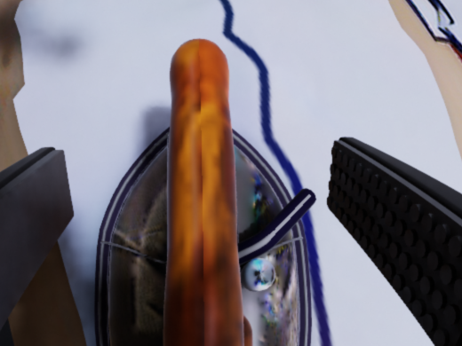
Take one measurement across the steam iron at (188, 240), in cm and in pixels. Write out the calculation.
Actual size ~ 14.7 cm
Endpoints: (98, 237), (306, 244)
Size in pixels = sqrt((306 - 98)**2 + (244 - 237)**2) = 208 px
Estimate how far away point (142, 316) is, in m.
0.21
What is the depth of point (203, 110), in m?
0.15
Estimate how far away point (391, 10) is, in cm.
31.8
